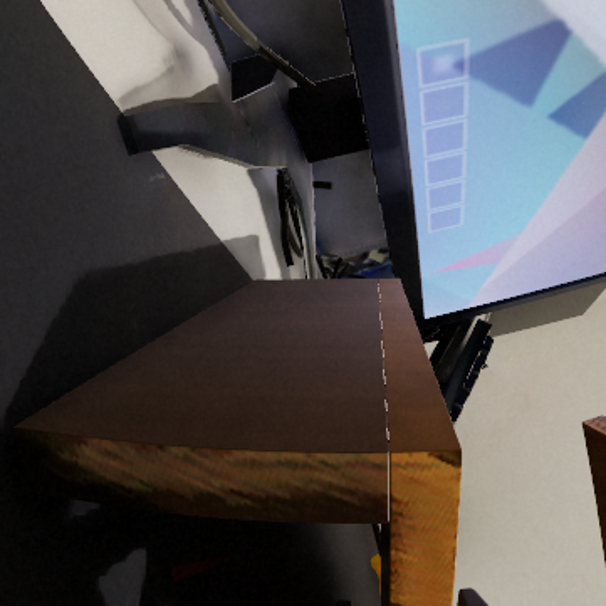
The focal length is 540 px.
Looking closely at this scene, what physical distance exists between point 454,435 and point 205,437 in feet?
0.130

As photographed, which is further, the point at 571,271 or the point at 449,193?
the point at 571,271

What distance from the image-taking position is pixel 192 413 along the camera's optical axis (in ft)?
0.313

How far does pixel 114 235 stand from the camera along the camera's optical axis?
14.9 cm

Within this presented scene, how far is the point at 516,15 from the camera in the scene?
21.4 cm

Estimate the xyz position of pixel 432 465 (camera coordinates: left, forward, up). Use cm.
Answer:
(-1.9, 7.7, -2.5)

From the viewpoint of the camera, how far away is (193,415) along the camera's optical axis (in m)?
0.095

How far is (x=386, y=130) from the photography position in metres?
0.274

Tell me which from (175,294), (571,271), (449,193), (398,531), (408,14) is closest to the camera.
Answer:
(398,531)

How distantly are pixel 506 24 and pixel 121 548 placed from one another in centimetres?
25.6

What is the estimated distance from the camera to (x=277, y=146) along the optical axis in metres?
0.286

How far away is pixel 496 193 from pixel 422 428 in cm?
30.2

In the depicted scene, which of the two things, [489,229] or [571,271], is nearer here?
[489,229]

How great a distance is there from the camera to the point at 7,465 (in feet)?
0.283

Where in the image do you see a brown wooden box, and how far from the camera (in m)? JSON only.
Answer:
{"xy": [311, 427], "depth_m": 0.089}

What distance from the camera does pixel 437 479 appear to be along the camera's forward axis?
77 mm

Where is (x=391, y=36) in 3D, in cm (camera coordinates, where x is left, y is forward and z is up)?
(-3.7, 21.7, 11.8)

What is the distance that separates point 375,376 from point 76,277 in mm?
75
